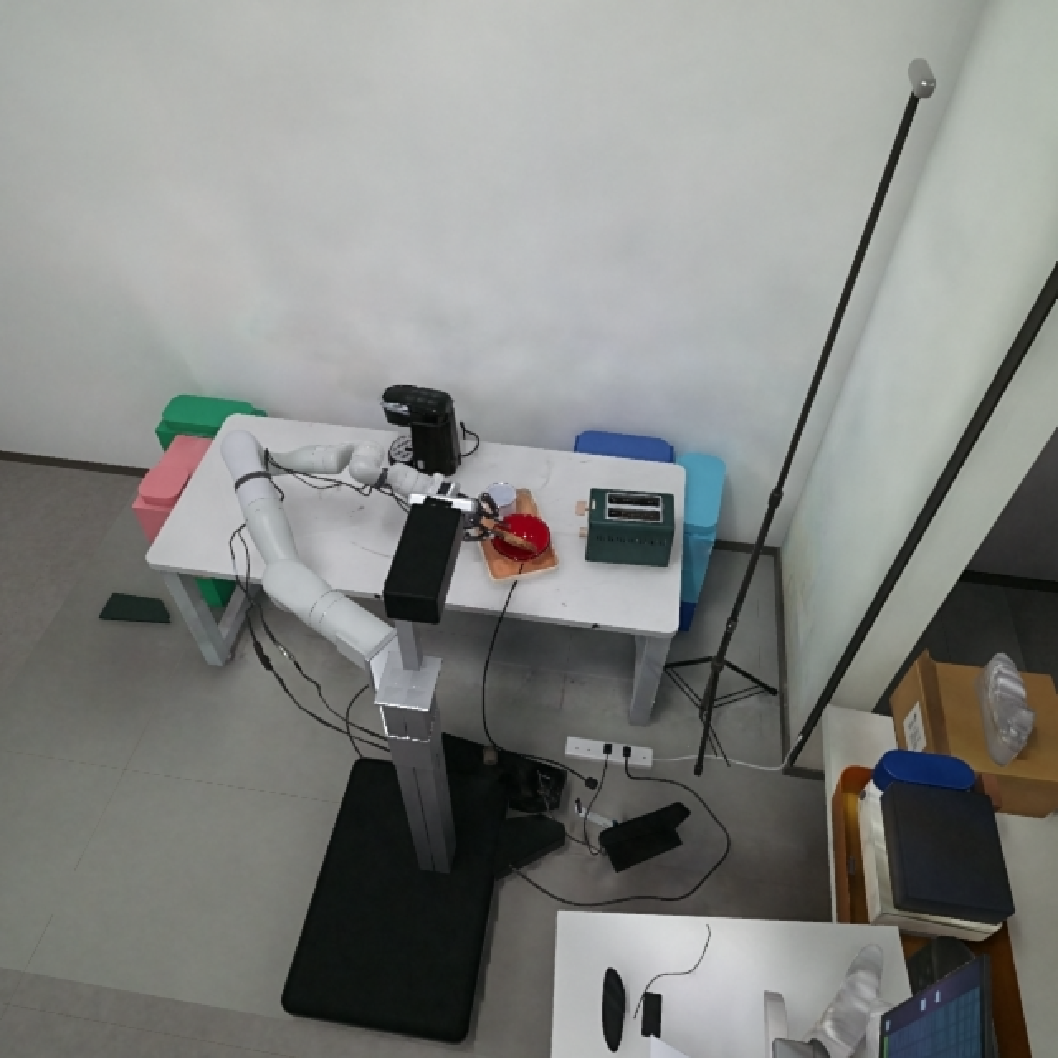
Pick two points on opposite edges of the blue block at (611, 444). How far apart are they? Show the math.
Actual span ≈ 29.6 cm
Edge pixels: (575, 440), (672, 451)
Apparent span = √((672 - 575)² + (451 - 440)²) = 98 px
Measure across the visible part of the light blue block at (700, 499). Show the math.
Actual span ≈ 35.8 cm
Edge pixels: (700, 455), (700, 573)
Apparent span = 573 - 455 = 118 px
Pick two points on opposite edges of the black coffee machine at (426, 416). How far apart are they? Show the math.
Actual span ≈ 27.9 cm
Edge pixels: (411, 385), (454, 472)
Apparent span = √((454 - 411)² + (472 - 385)²) = 97 px
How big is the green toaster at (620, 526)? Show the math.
Actual span ≈ 21.7 cm
Edge pixels: (587, 524), (674, 530)
Apparent span = √((674 - 587)² + (530 - 524)²) = 87 px
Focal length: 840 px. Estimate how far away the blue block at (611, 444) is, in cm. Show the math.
Depth = focal length × actual span / apparent span = 840 × 29.6 / 98 = 253.7 cm
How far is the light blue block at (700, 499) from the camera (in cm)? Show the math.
Depth = focal length × actual span / apparent span = 840 × 35.8 / 118 = 254.8 cm
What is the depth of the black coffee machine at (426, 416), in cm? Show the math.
Depth = focal length × actual span / apparent span = 840 × 27.9 / 97 = 241.6 cm
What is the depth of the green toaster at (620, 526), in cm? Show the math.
Depth = focal length × actual span / apparent span = 840 × 21.7 / 87 = 209.5 cm
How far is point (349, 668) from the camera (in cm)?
261.1
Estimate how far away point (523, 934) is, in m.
2.110
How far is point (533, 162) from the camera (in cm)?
201.6
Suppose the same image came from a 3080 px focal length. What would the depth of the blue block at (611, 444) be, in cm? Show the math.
Depth = focal length × actual span / apparent span = 3080 × 29.6 / 98 = 930.3 cm
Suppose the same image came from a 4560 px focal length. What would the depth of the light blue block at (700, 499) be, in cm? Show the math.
Depth = focal length × actual span / apparent span = 4560 × 35.8 / 118 = 1383.5 cm
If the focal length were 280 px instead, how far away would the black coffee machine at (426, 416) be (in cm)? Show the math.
Depth = focal length × actual span / apparent span = 280 × 27.9 / 97 = 80.5 cm
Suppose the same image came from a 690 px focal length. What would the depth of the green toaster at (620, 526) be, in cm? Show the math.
Depth = focal length × actual span / apparent span = 690 × 21.7 / 87 = 172.1 cm
